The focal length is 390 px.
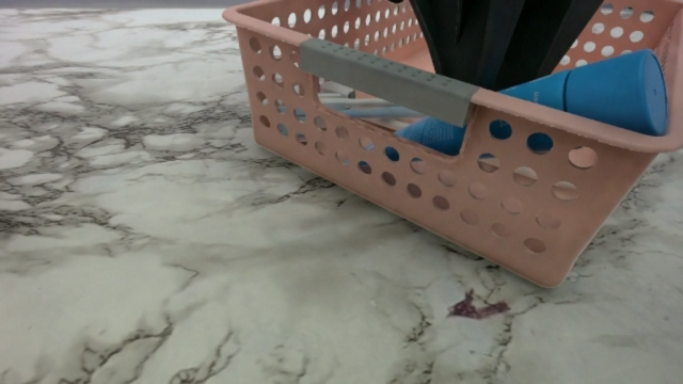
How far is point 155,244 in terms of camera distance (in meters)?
0.19

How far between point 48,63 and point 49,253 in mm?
252

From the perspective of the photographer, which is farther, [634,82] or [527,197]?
[527,197]

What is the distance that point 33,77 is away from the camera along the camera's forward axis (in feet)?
1.05

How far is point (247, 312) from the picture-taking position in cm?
16.1

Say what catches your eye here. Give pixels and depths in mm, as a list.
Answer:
- pink basket (449, 188): 178 mm

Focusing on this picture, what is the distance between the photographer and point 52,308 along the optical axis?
0.514ft

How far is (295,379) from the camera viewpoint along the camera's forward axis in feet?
0.46

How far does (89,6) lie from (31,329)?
508 mm

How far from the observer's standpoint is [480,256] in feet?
0.63

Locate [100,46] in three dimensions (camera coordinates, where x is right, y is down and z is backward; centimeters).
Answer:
(-23.8, -14.4, -38.5)

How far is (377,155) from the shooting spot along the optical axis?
19.4cm

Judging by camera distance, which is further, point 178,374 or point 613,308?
point 613,308

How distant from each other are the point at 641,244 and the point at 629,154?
0.367ft

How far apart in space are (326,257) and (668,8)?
33.9 centimetres

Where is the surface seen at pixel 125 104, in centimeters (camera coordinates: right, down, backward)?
(-16.4, -6.7, -29.5)

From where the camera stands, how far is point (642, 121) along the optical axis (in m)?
0.12

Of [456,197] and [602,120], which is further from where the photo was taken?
[456,197]
